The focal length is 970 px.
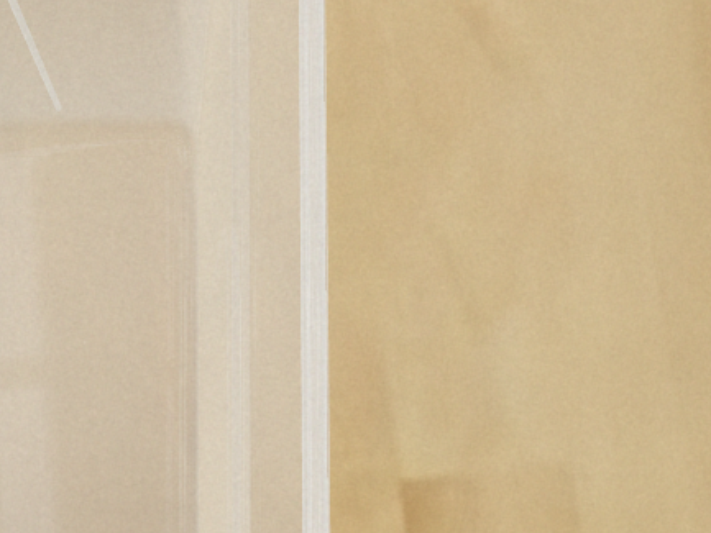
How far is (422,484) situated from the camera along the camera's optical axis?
0.246 m

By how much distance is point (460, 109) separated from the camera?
259mm

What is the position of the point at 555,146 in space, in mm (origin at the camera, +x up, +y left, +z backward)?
(30, -50, -261)

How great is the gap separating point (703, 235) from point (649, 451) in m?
0.057

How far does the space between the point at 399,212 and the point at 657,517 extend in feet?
0.328

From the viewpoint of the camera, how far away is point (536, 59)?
0.264 m

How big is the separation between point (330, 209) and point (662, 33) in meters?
0.097

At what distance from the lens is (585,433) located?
25.2 centimetres

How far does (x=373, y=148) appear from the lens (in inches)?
10.05

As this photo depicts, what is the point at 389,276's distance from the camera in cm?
25.1

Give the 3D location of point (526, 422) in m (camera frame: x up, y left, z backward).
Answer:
(-0.040, -0.042, -0.251)

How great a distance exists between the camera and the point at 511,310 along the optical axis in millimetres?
254

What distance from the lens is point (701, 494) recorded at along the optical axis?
0.254 meters

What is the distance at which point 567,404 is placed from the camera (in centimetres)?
25.3

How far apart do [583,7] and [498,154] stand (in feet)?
0.147

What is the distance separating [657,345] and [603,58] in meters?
0.075

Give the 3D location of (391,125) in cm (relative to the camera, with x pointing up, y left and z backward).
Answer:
(3.6, -0.8, -25.7)
